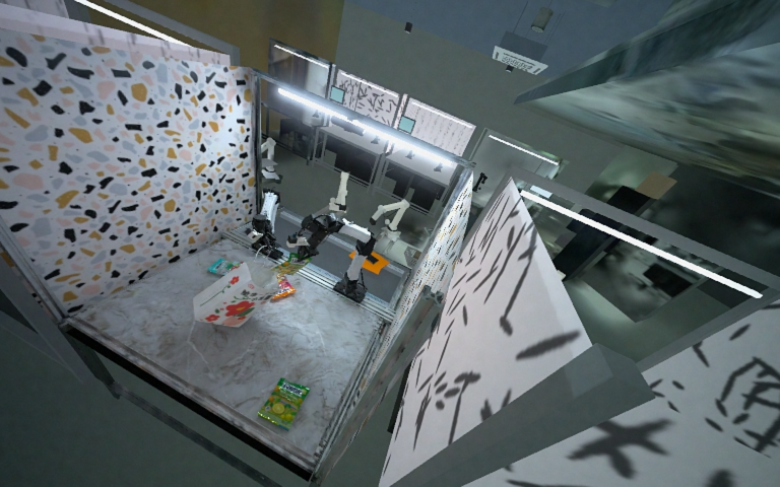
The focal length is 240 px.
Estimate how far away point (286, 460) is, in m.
0.882
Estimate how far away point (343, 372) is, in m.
1.119
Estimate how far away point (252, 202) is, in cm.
170.7
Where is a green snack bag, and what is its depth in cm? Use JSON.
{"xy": [289, 265], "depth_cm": 110.3}
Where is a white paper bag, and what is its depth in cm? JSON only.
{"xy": [249, 292], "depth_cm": 98.6}
